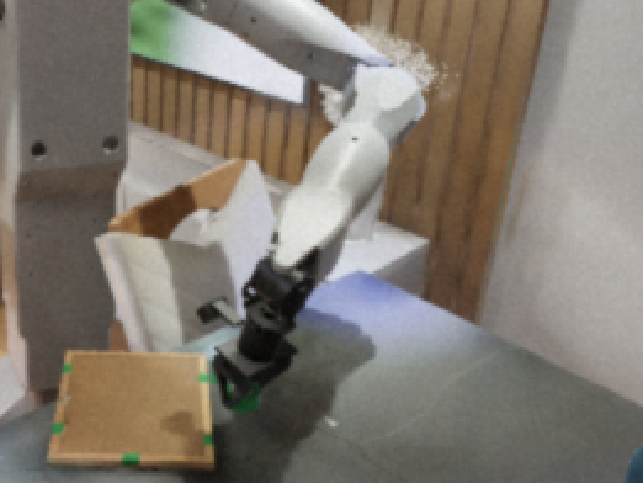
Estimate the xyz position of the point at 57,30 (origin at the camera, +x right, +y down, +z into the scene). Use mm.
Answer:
(-394, -318, 1406)

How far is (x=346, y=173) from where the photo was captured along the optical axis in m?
1.36

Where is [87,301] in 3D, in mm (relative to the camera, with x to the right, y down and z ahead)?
(-423, 109, 1695)

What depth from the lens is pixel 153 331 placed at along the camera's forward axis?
62.90 inches

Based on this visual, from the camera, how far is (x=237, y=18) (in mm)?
1552

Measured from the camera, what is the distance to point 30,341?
5.483ft

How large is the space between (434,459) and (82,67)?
0.78 metres

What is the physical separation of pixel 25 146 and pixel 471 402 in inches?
31.35

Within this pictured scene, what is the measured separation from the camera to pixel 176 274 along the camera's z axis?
164.7 centimetres

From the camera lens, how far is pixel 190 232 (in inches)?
87.86

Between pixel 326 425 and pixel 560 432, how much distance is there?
343 mm

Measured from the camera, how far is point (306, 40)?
154.1 cm

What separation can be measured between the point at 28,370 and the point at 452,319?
0.77 metres

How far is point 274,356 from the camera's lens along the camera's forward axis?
4.284ft

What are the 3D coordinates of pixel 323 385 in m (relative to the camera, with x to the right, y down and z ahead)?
(0.001, 0.226, 1.520)

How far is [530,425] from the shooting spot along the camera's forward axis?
149.1 centimetres
